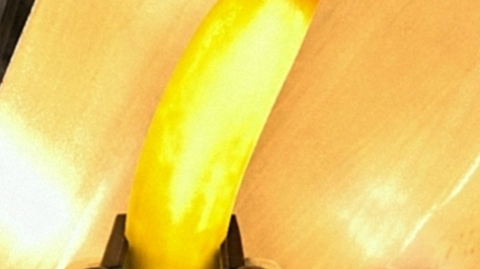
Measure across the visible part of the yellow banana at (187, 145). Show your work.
True size: about 3.1 cm
Endpoints: (146, 133), (247, 163)
Apparent size = sqrt((247 - 146)^2 + (163 - 133)^2) = 105 px
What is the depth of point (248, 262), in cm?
15.1
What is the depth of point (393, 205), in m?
0.214
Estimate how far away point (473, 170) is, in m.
0.208
